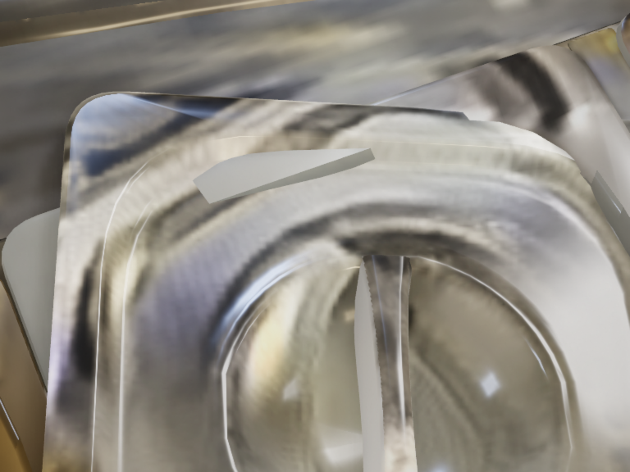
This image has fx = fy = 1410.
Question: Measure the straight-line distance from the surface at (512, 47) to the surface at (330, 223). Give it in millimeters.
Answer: 73

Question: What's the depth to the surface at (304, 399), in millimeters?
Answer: 332

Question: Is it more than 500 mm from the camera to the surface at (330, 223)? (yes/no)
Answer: no

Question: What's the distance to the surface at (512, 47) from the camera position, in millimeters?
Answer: 371

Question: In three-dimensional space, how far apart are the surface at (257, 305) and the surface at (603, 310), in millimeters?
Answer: 84

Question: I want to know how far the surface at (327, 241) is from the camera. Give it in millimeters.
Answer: 338

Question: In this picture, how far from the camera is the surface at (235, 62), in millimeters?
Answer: 363

